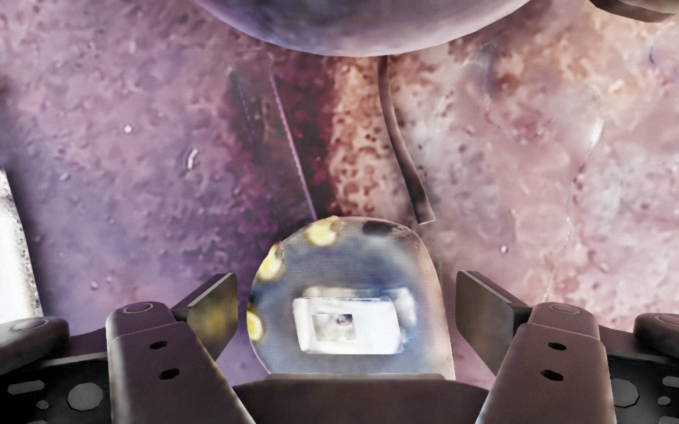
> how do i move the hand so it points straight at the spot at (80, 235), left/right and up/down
left: 11.4 cm / up: 2.0 cm
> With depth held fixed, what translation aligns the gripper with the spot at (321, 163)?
left: 1.0 cm / up: 5.0 cm
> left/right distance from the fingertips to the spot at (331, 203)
left: 0.6 cm
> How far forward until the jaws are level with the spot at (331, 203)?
~1.0 cm
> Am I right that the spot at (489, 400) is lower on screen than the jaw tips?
yes
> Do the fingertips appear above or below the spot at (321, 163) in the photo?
below
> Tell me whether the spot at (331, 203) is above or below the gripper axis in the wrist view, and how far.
up: 3.3 cm
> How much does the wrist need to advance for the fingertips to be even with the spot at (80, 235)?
~1.1 cm
